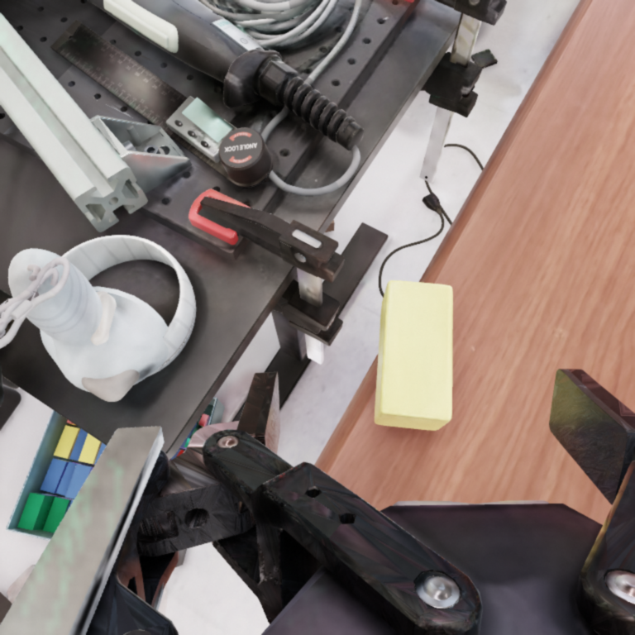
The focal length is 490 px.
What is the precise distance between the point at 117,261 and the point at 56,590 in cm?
29.6

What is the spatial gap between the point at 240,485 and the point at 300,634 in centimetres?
3.3

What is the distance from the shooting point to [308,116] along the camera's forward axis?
0.349 metres

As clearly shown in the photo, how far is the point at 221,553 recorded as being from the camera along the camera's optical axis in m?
0.112

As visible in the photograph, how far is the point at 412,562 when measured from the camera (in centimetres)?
7.2

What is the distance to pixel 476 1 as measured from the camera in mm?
384

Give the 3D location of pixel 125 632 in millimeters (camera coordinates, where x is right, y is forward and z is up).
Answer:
(-26, 66, -42)

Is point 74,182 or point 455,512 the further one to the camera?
point 74,182

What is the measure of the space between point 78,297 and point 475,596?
20.9 centimetres

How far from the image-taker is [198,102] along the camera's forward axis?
0.350 meters

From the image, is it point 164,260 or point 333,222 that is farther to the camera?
point 333,222

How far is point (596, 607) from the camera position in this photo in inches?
2.57

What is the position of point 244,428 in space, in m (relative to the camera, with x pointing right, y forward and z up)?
(-0.018, 0.120, -0.027)

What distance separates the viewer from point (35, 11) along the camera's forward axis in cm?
41.2

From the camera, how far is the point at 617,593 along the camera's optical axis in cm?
6.6

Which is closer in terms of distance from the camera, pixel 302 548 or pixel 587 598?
pixel 587 598

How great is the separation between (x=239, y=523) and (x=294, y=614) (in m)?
0.042
